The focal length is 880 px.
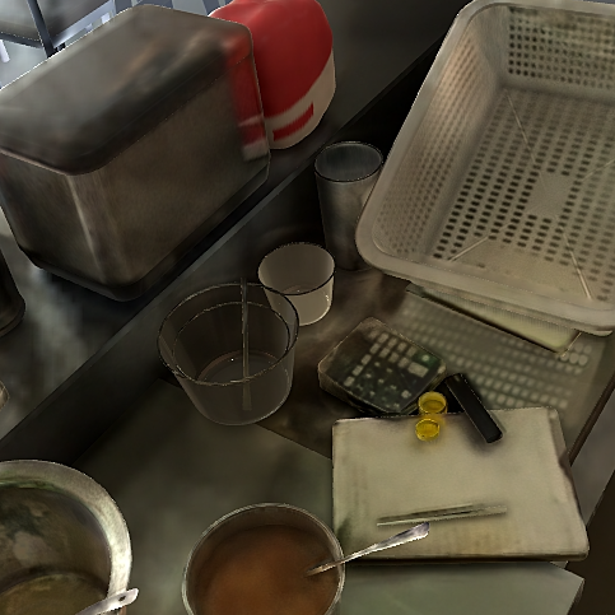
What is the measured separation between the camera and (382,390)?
1089 millimetres

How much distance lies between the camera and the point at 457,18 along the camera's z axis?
1266 millimetres

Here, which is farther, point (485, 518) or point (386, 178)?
point (386, 178)

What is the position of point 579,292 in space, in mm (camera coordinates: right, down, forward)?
(362, -20, 1172)

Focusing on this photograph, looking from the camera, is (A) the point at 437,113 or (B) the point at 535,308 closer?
(B) the point at 535,308

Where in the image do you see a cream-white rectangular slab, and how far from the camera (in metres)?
[439, 471], 0.998 metres

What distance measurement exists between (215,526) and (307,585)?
10.9 centimetres

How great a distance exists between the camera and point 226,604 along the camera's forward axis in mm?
851

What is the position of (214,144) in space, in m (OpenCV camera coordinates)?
(-0.116, -0.204, 1.111)

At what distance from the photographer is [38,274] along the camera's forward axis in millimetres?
1151

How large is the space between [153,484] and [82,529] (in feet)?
0.48

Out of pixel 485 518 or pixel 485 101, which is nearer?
pixel 485 518

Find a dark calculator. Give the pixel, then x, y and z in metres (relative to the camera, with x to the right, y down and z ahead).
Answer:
[392,380], at (0.106, 0.091, 1.100)

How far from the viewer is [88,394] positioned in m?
1.07

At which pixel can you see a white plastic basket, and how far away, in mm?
[611,120], 1279 mm

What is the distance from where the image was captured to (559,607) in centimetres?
88.2

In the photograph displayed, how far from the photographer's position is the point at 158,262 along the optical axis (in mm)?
1092

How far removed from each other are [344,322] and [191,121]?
0.34 meters

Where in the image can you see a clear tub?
(209, 321)

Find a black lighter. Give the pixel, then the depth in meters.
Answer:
(461, 395), 1.061 meters

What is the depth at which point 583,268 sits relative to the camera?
3.891 ft

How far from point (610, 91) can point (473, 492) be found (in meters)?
0.65
